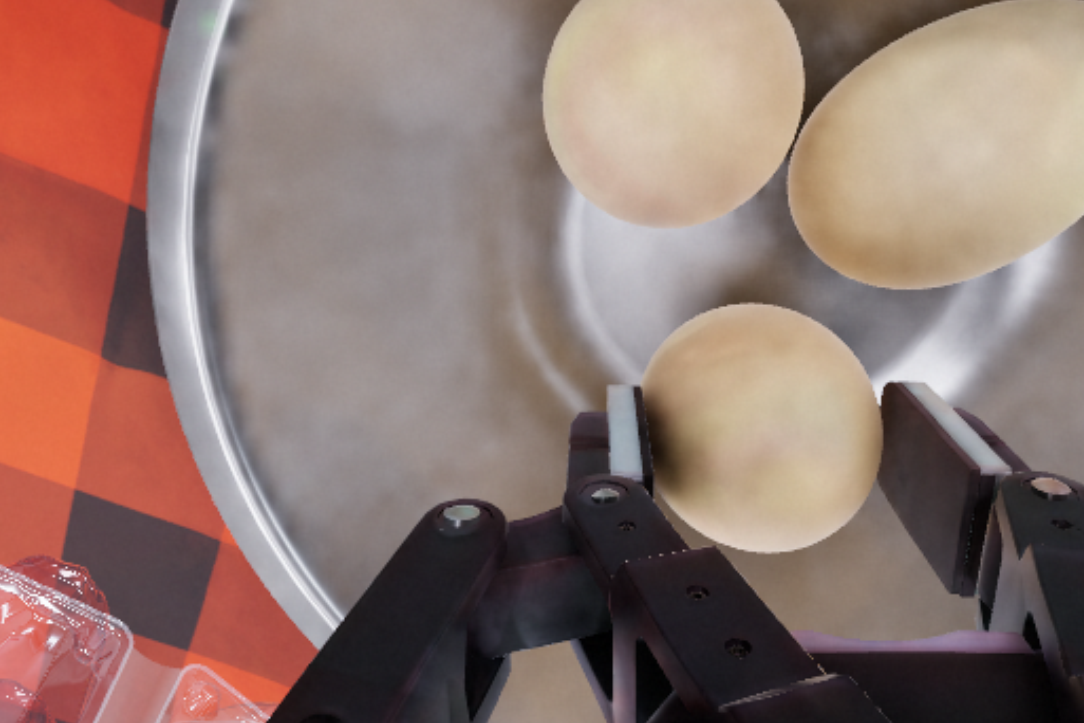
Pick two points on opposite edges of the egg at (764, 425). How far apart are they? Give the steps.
Actual size ≈ 4.6 cm
Edges: (747, 304), (782, 551)
Size in pixels = √((782 − 747)² + (551 − 304)²) = 249 px
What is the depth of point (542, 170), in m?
0.182
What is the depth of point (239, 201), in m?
0.122
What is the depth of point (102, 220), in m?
0.196
